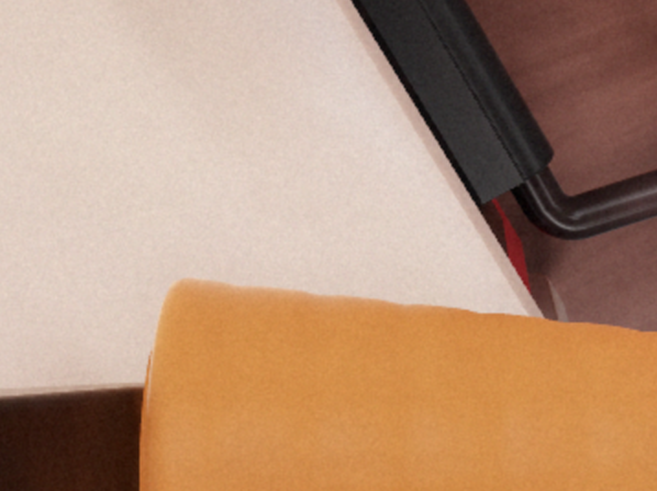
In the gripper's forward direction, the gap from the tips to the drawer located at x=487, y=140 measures 10.1 cm.
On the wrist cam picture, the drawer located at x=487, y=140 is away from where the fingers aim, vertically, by 0.8 cm up.
